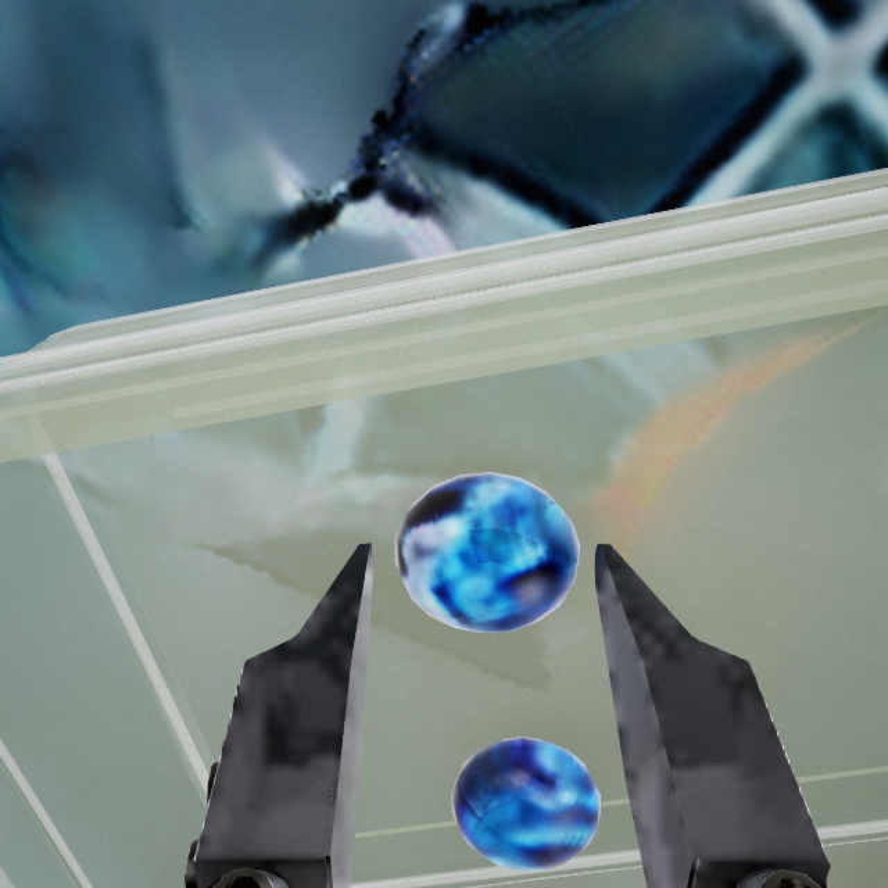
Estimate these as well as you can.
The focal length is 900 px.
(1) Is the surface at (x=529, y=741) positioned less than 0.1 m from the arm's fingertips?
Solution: Yes
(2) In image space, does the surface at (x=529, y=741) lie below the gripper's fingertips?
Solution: Yes
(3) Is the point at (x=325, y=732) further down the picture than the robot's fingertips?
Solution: Yes
